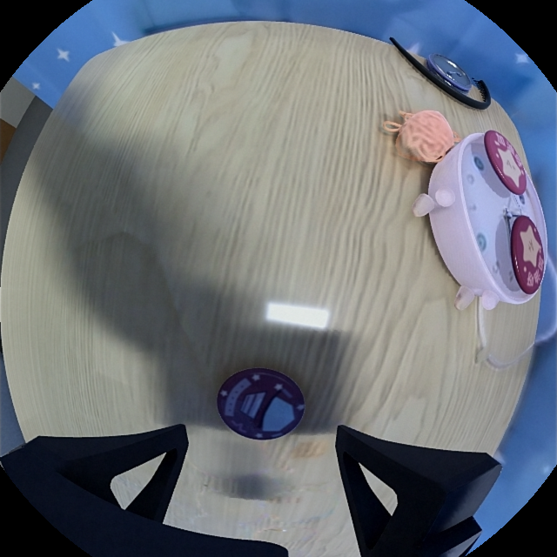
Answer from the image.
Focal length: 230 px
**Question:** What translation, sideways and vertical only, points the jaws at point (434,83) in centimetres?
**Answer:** right: 16.4 cm and up: 27.3 cm

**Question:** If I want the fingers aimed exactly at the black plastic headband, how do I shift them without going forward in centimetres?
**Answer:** right: 16.1 cm and up: 27.6 cm

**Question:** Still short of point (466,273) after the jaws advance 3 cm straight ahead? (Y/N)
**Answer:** N

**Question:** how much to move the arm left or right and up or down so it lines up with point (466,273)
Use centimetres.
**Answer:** right: 12.5 cm and up: 8.2 cm

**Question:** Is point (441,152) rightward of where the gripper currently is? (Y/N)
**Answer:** Y

